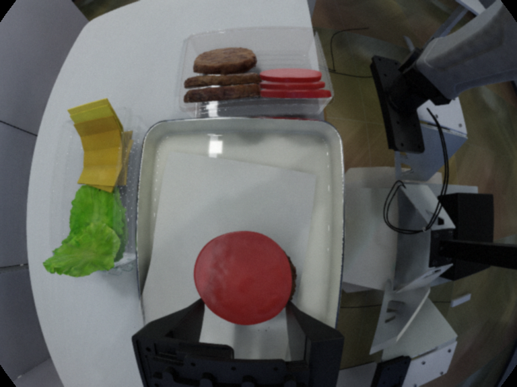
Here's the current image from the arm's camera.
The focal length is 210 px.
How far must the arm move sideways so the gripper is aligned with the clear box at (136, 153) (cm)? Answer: Roughly 13.6 cm to the left for the clear box at (136, 153).
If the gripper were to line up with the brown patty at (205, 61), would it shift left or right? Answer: Should be left.
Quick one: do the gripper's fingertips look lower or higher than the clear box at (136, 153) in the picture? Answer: The gripper's fingertips are lower in the picture.
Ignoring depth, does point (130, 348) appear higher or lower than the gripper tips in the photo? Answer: Point (130, 348) is lower in the photo.
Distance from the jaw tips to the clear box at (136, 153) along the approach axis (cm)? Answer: 3.2 cm ahead.
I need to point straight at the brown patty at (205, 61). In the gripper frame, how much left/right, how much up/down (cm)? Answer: To center the brown patty at (205, 61) on the tool axis, the gripper moves 5.8 cm to the left and 28.2 cm up.
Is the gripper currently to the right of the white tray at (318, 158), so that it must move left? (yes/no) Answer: No
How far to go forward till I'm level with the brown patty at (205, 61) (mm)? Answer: 25 mm.
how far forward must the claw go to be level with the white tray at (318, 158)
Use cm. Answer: 7.5 cm.
